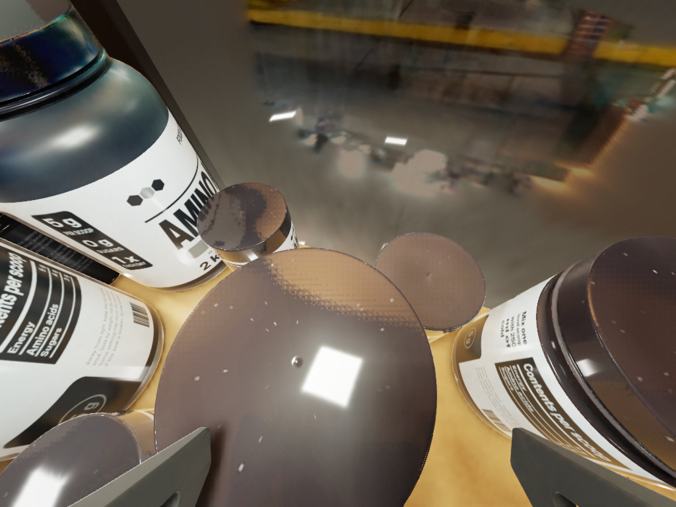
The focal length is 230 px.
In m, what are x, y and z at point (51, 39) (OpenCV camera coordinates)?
(-0.168, -0.126, 0.133)

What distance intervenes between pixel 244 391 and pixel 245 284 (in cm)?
5.0

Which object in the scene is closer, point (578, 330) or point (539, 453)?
point (539, 453)

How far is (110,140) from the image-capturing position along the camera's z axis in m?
0.160

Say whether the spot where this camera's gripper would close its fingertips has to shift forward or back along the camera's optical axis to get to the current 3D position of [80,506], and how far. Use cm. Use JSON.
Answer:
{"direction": "back", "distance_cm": 3.3}

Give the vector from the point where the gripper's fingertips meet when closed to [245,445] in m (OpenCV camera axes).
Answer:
(-0.044, 0.010, 0.012)

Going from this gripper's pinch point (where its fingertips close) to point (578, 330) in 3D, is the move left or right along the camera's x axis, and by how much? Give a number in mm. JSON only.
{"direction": "right", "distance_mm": 115}

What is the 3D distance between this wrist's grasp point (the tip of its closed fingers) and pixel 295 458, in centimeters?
2.9

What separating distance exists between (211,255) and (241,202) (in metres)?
0.092

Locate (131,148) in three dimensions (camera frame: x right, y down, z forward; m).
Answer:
(-0.156, -0.080, 0.172)

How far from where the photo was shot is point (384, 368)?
10.0 centimetres

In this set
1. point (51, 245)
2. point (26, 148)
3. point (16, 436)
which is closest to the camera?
point (26, 148)

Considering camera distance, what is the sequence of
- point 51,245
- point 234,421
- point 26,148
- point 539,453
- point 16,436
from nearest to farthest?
point 539,453
point 234,421
point 26,148
point 16,436
point 51,245

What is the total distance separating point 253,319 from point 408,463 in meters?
0.087

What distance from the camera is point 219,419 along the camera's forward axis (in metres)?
0.092

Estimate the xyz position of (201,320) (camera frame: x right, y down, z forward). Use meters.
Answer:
(-0.068, 0.033, 0.113)

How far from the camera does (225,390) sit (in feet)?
0.320

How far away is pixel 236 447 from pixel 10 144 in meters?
0.217

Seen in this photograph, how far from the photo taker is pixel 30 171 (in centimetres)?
14.4

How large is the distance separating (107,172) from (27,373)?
14.6 cm

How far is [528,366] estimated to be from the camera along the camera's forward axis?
0.147m

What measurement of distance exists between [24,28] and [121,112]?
49 mm

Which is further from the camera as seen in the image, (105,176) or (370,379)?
(105,176)

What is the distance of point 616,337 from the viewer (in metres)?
0.105

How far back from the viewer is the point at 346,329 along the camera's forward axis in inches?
4.30

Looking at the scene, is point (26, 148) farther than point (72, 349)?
No

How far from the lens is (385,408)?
0.305 ft
